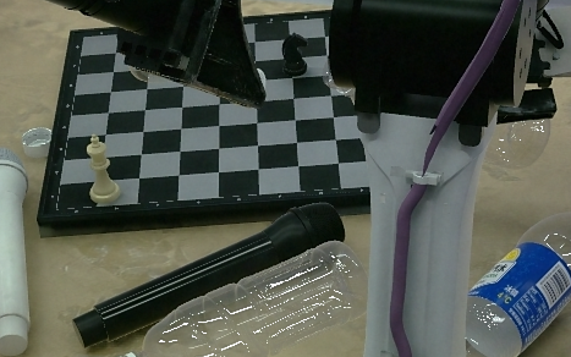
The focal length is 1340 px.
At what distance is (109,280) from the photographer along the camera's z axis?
111.9 centimetres

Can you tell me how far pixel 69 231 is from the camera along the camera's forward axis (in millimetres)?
1165

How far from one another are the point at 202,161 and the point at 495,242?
27.1cm

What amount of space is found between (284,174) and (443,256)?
51.0 centimetres

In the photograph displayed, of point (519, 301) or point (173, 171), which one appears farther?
point (173, 171)

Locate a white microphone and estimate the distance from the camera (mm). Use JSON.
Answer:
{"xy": [6, 237], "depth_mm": 1116}

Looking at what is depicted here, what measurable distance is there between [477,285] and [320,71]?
371 mm

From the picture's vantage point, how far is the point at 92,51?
1366mm

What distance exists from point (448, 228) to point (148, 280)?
19.14 inches

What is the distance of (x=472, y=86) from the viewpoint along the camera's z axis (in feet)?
2.072

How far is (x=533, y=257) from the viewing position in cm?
101.5

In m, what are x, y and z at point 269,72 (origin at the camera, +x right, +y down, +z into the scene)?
(-0.016, -0.103, 1.313)

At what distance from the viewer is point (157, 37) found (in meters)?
0.922

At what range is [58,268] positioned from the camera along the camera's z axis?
1.136 metres

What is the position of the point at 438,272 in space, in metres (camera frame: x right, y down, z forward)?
(0.078, 0.047, 0.684)

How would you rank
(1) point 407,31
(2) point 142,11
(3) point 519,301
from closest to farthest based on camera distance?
1. (1) point 407,31
2. (2) point 142,11
3. (3) point 519,301

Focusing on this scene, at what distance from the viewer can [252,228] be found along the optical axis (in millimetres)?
1161

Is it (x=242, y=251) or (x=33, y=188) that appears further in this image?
(x=33, y=188)
